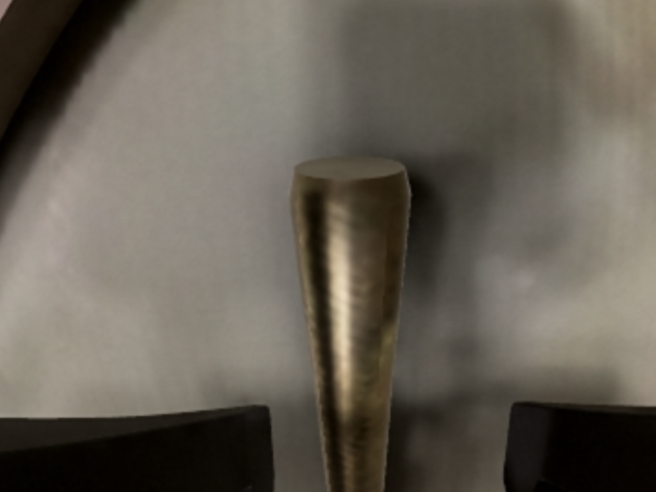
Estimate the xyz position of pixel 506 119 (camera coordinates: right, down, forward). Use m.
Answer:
(0.029, -0.021, 0.080)

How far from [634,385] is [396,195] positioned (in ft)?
0.232

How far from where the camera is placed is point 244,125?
0.083m

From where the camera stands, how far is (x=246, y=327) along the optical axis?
0.095 metres

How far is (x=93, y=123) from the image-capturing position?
0.277 ft

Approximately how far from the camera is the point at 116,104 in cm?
8.3

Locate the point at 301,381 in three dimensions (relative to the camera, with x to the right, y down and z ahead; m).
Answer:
(-0.005, 0.026, 0.098)

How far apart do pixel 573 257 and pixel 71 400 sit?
108 mm

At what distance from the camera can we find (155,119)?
3.30 inches

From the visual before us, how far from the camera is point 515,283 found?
0.291ft

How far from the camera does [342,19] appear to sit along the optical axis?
7.7 cm

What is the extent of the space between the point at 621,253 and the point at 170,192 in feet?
0.271

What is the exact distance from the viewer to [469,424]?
0.325 ft

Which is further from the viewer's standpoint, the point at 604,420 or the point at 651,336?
the point at 651,336

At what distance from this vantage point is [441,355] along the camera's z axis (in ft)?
0.309

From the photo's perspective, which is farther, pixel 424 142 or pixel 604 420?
pixel 424 142

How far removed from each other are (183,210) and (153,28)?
0.105 ft

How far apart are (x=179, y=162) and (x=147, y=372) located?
4.3 centimetres

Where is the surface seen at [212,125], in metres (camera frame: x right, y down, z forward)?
(-0.019, -0.020, 0.084)

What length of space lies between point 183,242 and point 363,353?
0.125 ft
